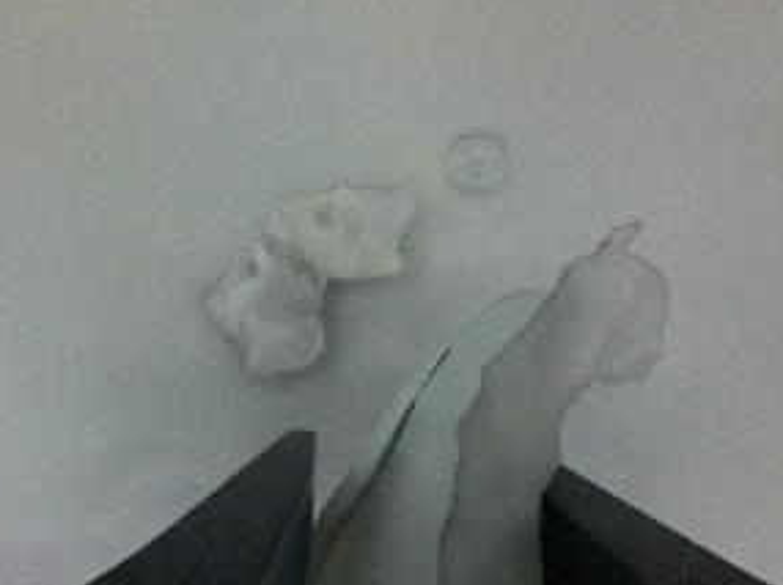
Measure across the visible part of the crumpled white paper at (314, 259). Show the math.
Physical size ≈ 10.0 cm
Opposite edges: (231, 345), (385, 187)
Size in pixels = √((385 − 231)² + (345 − 187)²) = 221 px
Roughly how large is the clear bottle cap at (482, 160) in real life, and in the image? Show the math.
Physical size ≈ 3.1 cm
Opposite edges: (445, 160), (511, 160)
Size in pixels = 511 − 445 = 66 px
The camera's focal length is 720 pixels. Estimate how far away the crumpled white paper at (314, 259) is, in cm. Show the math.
Depth = focal length × physical size ÷ size in pixels = 720 × 10.0 ÷ 221 = 32.6 cm
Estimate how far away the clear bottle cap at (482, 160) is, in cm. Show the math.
Depth = focal length × physical size ÷ size in pixels = 720 × 3.1 ÷ 66 = 33.8 cm
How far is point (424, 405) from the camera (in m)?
0.082
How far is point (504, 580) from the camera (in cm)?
7.7
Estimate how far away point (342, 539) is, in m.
0.085
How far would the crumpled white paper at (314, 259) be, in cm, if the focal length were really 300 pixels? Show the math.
Depth = focal length × physical size ÷ size in pixels = 300 × 10.0 ÷ 221 = 13.6 cm
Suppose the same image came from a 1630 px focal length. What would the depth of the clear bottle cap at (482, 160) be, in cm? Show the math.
Depth = focal length × physical size ÷ size in pixels = 1630 × 3.1 ÷ 66 = 76.6 cm
